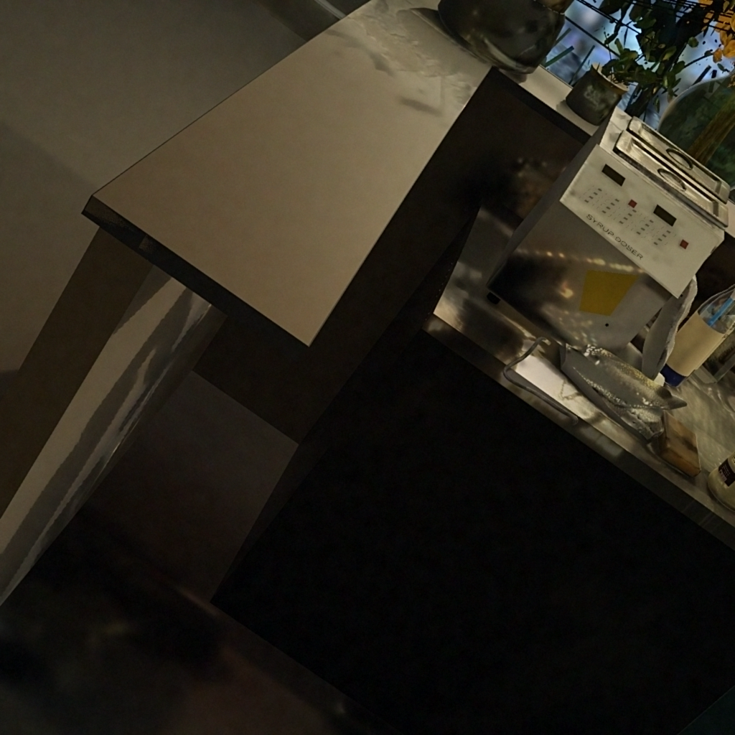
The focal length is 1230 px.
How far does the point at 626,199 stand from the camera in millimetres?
2256

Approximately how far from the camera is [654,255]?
223.7 cm

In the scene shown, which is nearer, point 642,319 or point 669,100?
point 642,319

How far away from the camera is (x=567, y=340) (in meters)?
2.445

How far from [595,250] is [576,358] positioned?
0.722ft

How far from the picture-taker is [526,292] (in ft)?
7.969

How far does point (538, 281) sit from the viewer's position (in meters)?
2.412

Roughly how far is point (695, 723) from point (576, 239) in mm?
922

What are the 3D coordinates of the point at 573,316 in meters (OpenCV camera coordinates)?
(0.407, -0.100, 2.422)

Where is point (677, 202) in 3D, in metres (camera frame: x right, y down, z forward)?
(0.581, -0.310, 2.295)

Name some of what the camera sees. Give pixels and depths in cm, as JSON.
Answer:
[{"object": "small potted plant", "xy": [597, 92], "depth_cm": 268.1}, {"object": "crumpled cloth", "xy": [634, 377], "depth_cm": 237.6}, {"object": "brown rectangular block", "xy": [685, 448], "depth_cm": 241.2}, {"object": "white machine", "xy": [568, 273], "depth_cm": 238.9}]

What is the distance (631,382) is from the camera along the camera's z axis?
2367 mm

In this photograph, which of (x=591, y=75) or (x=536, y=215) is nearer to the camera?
(x=536, y=215)

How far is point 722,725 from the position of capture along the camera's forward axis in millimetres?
2152

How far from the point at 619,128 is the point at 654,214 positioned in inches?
10.94

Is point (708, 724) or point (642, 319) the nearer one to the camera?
point (708, 724)

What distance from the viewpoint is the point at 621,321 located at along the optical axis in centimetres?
239.8

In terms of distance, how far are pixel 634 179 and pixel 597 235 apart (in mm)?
130
